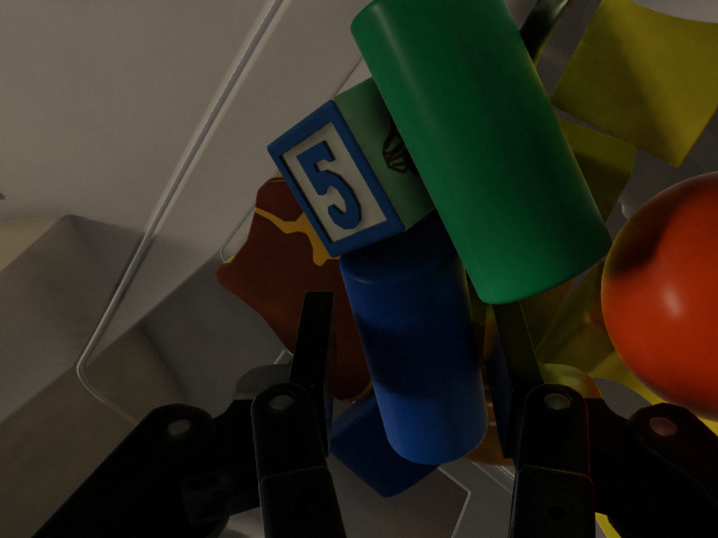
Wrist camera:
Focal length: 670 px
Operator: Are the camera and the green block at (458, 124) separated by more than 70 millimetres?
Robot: yes
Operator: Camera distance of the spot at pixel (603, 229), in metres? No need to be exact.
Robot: 0.12 metres
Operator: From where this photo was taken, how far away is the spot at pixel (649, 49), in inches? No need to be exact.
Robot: 5 inches
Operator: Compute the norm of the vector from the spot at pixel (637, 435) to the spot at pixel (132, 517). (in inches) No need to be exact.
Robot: 3 inches
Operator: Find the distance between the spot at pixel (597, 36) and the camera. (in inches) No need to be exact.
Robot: 5 inches
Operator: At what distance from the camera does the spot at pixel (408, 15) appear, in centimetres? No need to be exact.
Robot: 11 centimetres
